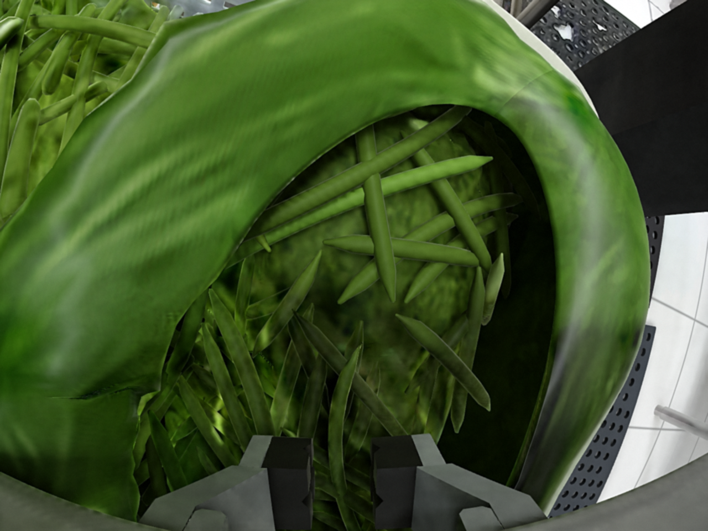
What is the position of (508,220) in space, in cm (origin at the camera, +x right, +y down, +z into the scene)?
(5.4, -1.6, 11.9)

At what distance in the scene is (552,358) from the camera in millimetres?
78

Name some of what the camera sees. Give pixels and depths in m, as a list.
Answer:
- untrimmed green bean (340, 412): 0.089 m

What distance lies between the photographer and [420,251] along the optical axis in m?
0.09

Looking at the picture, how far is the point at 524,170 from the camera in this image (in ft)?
0.41

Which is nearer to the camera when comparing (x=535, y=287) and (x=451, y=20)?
(x=451, y=20)

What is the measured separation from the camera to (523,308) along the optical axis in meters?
0.12

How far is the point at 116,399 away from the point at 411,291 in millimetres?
76

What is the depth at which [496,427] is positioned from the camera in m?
0.12

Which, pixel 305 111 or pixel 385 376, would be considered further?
pixel 385 376

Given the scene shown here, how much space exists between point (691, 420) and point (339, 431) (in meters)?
0.94

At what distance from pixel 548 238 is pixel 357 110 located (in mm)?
84

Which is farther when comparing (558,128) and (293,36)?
(558,128)

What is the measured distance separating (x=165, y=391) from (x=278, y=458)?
4.6cm

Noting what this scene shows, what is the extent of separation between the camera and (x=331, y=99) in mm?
68

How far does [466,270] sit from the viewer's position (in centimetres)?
11.1

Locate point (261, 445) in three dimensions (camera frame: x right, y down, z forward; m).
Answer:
(-0.021, 0.041, 0.074)

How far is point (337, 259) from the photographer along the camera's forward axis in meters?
0.10
